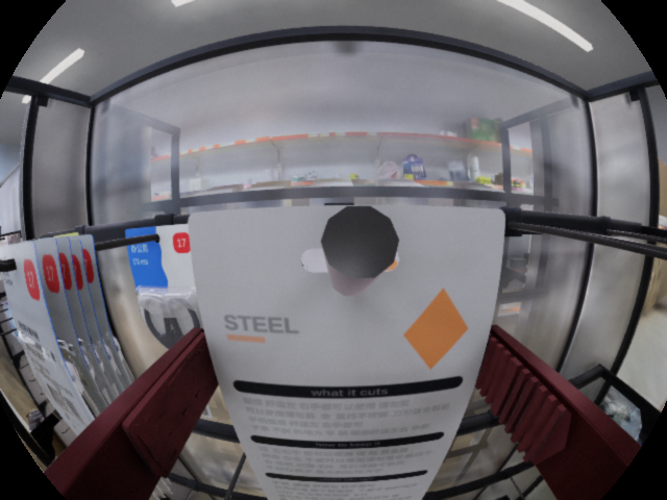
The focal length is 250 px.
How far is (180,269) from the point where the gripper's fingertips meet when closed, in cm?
18.7

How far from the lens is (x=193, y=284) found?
198 millimetres

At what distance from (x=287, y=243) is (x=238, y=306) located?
2.3cm

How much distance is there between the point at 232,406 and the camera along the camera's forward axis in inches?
2.87

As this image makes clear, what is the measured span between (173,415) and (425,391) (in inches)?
2.93

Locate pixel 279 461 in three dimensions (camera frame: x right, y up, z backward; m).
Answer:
(-0.023, -0.091, -0.079)

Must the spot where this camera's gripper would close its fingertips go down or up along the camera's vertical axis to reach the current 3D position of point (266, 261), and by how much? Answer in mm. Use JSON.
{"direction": "up", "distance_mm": 33}

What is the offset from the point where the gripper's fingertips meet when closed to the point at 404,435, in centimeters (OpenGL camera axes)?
(2.2, -3.3, -0.2)

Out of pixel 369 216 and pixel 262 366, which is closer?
pixel 369 216

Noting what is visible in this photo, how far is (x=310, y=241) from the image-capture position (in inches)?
2.41

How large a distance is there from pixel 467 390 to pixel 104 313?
16.6 centimetres

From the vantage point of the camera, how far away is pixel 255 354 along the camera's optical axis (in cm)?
6.8

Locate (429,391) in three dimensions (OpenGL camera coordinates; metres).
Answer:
(0.032, -0.046, -0.070)

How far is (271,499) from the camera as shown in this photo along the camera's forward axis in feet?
0.292

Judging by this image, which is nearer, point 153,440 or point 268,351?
point 153,440

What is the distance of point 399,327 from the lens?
65 millimetres

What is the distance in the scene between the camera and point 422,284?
0.206ft

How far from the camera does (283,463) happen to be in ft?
0.260

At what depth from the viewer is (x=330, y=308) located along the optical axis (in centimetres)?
6.4

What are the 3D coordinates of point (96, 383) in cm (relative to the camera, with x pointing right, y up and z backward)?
(-11.8, -6.7, -7.2)

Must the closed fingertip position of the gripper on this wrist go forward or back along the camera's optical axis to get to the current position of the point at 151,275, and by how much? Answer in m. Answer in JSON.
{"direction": "forward", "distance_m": 0.122}

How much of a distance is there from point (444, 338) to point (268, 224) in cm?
5.8

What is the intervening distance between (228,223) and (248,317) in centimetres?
2.6

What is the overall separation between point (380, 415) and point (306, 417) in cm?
2.5
